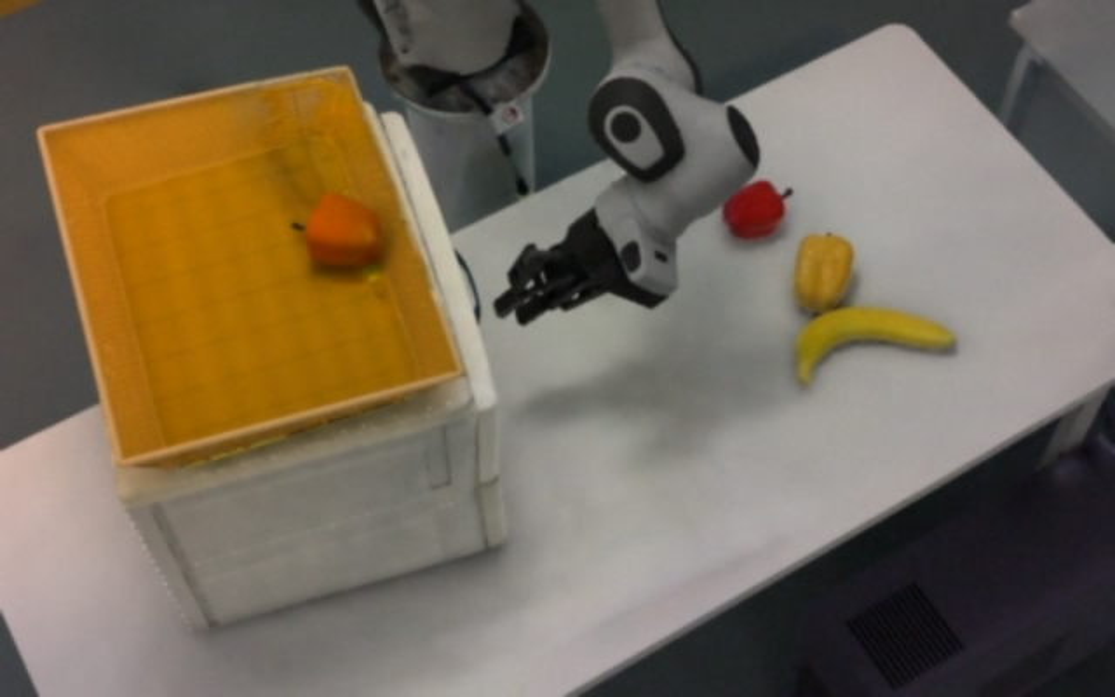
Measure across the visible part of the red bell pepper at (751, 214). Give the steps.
Real size: about 7.7 cm
Opposite edges: (742, 238), (765, 181)
Size in pixels = sqrt((765 - 742)^2 + (238 - 181)^2) = 61 px
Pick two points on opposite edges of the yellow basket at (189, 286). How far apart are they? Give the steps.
Real size: about 33.0 cm
Opposite edges: (78, 305), (411, 225)
Size in pixels = sqrt((411 - 78)^2 + (305 - 225)^2) = 342 px
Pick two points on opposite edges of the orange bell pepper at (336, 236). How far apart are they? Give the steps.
Real size: about 7.0 cm
Opposite edges: (336, 193), (336, 264)
Size in pixels = 264 - 193 = 71 px
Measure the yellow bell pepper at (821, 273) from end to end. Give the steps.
Real size: about 9.6 cm
Opposite edges: (812, 311), (831, 235)
Size in pixels = sqrt((831 - 812)^2 + (311 - 235)^2) = 78 px
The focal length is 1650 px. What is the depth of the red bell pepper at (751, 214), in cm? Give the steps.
Depth = focal length * real size / size in pixels = 1650 * 7.7 / 61 = 208.3 cm
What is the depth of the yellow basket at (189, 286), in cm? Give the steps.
Depth = focal length * real size / size in pixels = 1650 * 33.0 / 342 = 159.2 cm
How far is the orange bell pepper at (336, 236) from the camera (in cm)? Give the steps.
Depth = focal length * real size / size in pixels = 1650 * 7.0 / 71 = 162.7 cm
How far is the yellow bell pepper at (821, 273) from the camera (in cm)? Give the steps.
Depth = focal length * real size / size in pixels = 1650 * 9.6 / 78 = 203.1 cm
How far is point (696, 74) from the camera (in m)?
1.773
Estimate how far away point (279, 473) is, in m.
1.601
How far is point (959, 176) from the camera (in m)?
2.151
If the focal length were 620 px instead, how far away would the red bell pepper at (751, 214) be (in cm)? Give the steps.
Depth = focal length * real size / size in pixels = 620 * 7.7 / 61 = 78.3 cm
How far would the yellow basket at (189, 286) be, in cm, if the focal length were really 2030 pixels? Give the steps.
Depth = focal length * real size / size in pixels = 2030 * 33.0 / 342 = 195.9 cm
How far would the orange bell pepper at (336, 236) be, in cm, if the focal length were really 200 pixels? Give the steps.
Depth = focal length * real size / size in pixels = 200 * 7.0 / 71 = 19.7 cm
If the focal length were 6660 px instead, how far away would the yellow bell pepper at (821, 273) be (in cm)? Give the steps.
Depth = focal length * real size / size in pixels = 6660 * 9.6 / 78 = 819.7 cm
